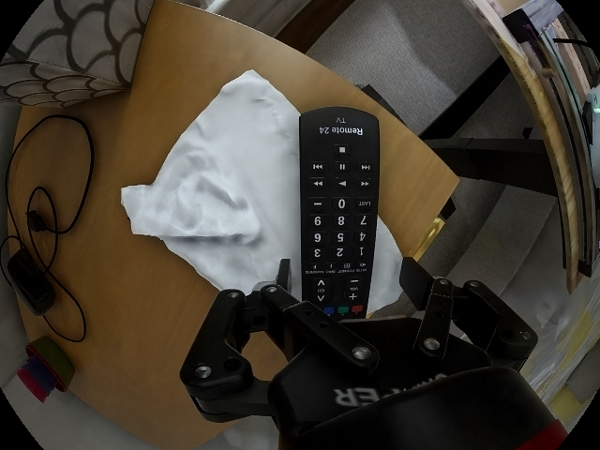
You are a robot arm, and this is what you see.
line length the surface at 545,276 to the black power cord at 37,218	118 cm
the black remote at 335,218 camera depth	14 cm
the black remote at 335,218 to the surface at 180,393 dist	31 cm
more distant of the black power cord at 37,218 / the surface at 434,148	the surface at 434,148
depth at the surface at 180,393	23 cm
